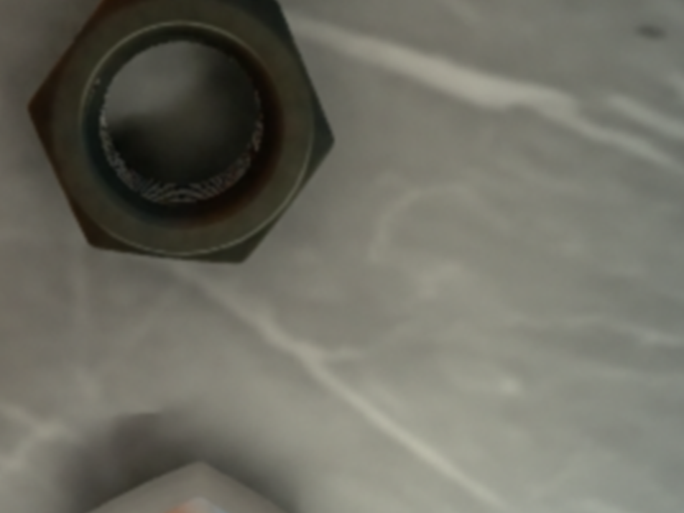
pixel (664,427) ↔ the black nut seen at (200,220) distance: 5.3cm
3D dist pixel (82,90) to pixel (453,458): 5.3cm
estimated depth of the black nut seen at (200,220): 12.9cm
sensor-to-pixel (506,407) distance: 14.9cm
